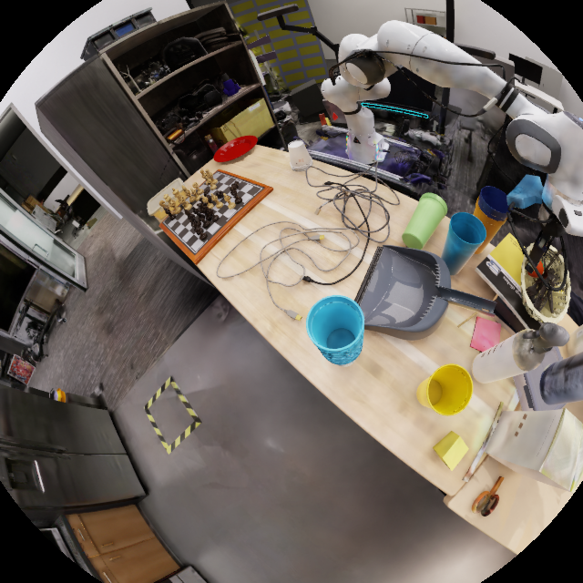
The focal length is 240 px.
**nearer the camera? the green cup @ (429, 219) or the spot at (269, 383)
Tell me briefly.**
Should be the green cup @ (429, 219).

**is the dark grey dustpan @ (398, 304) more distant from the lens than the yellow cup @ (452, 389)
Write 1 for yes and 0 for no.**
1

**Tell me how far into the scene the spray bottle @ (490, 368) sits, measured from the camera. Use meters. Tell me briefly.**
Roughly 0.320 metres from the viewpoint.

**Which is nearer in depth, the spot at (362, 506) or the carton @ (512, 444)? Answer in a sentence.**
The carton @ (512, 444) is closest.

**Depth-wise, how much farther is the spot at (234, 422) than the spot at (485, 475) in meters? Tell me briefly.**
By about 1.134 metres.

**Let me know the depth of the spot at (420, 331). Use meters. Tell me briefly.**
Approximately 0.413 metres.

